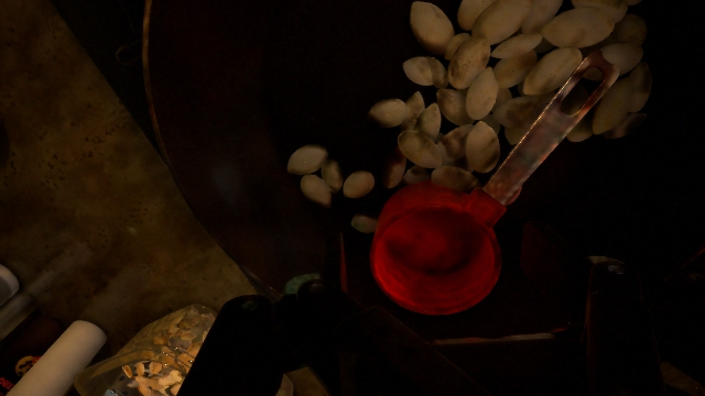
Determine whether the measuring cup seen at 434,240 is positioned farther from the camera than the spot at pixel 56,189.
No.

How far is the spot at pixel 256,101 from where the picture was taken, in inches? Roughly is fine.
7 in.

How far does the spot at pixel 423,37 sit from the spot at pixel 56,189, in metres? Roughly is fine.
0.31 m.

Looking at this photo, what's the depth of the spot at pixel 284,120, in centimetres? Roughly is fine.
18 cm.

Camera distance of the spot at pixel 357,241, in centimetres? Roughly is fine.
20 cm.

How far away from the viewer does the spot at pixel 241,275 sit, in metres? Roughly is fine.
0.33 m.

